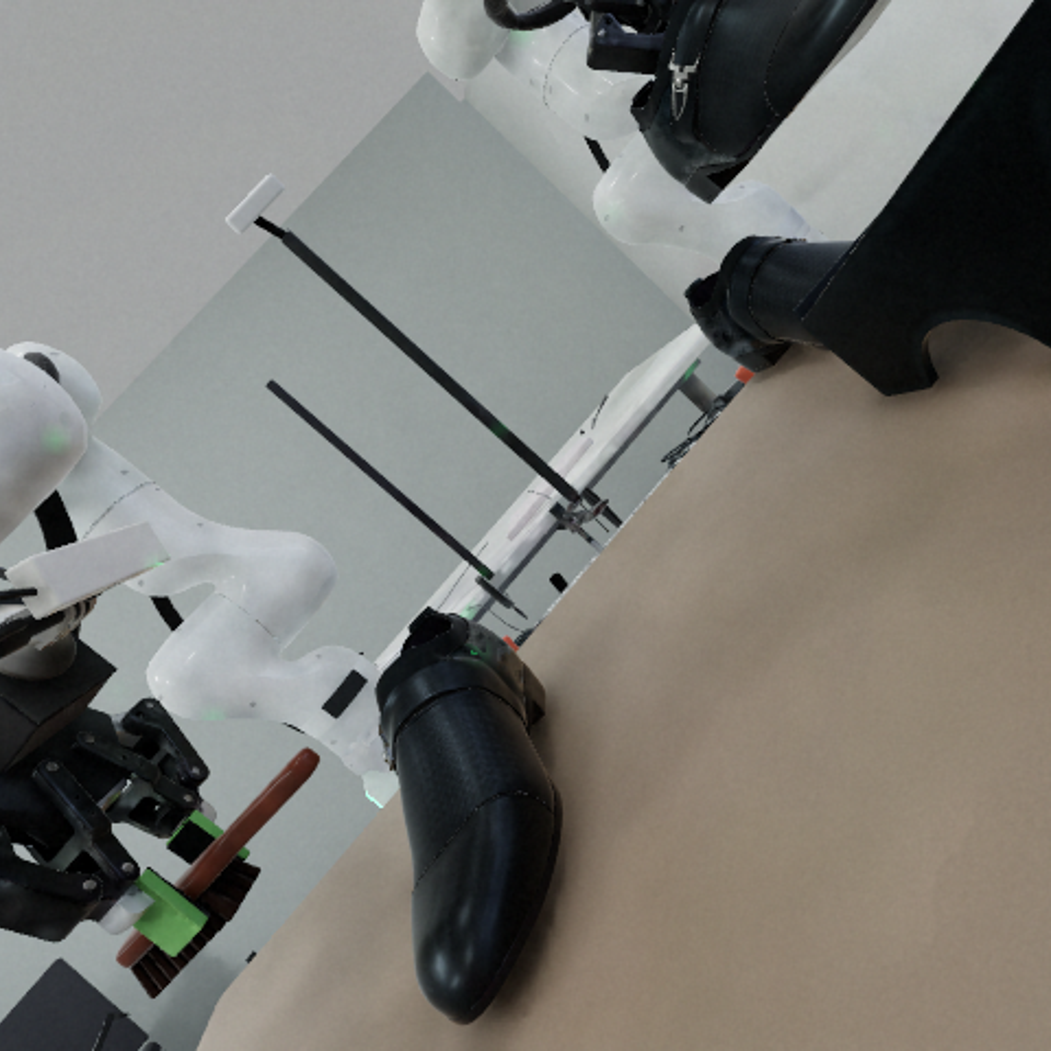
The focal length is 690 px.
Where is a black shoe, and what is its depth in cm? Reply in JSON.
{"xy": [449, 804], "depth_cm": 32.0}
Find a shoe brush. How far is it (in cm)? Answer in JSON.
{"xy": [233, 881], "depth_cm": 34.2}
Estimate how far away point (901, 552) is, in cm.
26.9
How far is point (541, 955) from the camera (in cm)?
26.9
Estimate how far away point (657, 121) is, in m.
0.502
